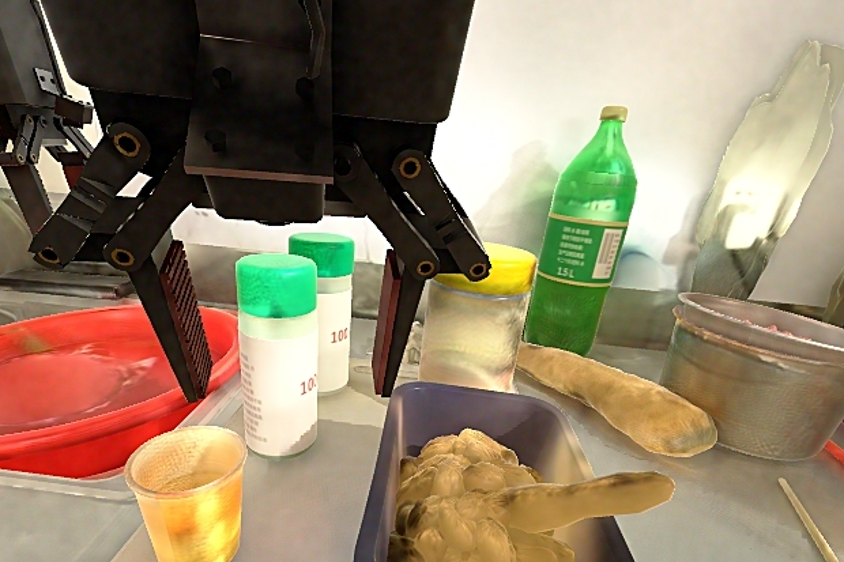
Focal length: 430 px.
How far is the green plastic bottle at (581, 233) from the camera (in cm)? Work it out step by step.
True span ≈ 10.2 cm
Edges: (545, 224), (623, 244)
Apparent span = sqrt((623 - 545)^2 + (244 - 224)^2) = 81 px
Depth = focal length * true span / apparent span = 430 * 10.2 / 81 = 54.1 cm
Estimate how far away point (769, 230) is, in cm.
59.4
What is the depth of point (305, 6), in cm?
8.4
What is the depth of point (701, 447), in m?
0.410
